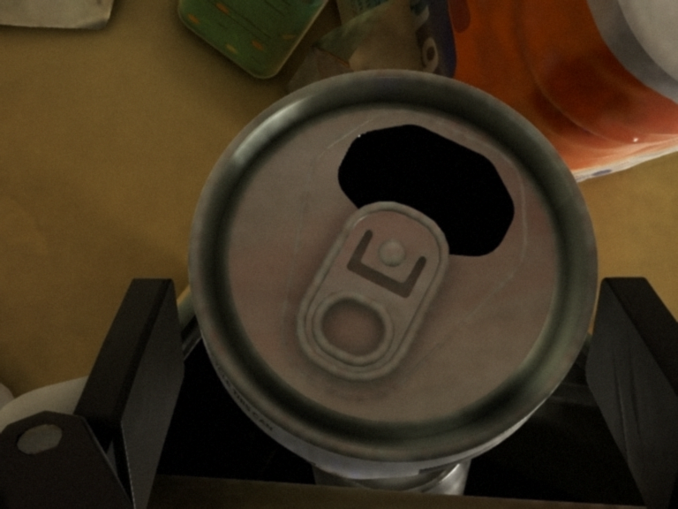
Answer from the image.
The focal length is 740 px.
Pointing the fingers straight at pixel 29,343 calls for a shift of 0.208 meters to the left and 0.201 meters down.
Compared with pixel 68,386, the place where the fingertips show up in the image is higher.
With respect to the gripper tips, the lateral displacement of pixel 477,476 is 0.071 meters to the right.
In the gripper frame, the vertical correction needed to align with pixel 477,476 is 0.239 meters down.
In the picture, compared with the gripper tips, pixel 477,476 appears lower.
